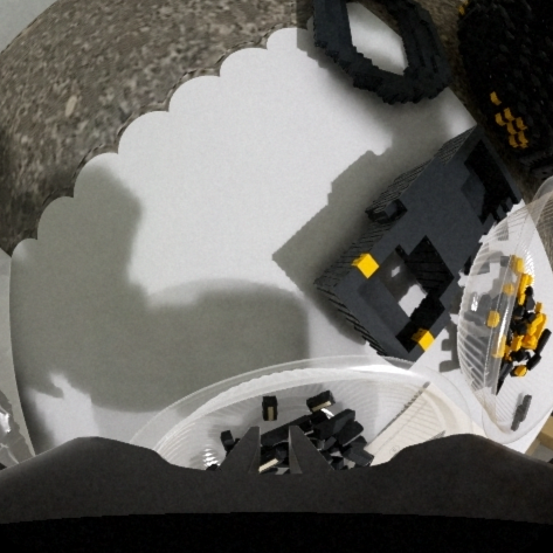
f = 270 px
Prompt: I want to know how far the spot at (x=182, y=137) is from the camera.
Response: 12.8 cm.

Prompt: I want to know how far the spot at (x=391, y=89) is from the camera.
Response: 12.3 cm.

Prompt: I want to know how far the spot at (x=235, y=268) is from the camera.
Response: 13.6 cm.

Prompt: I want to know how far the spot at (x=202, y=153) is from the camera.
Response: 13.0 cm.

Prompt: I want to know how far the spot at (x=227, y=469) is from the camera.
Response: 7.9 cm.

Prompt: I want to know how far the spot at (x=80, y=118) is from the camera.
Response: 11.8 cm.

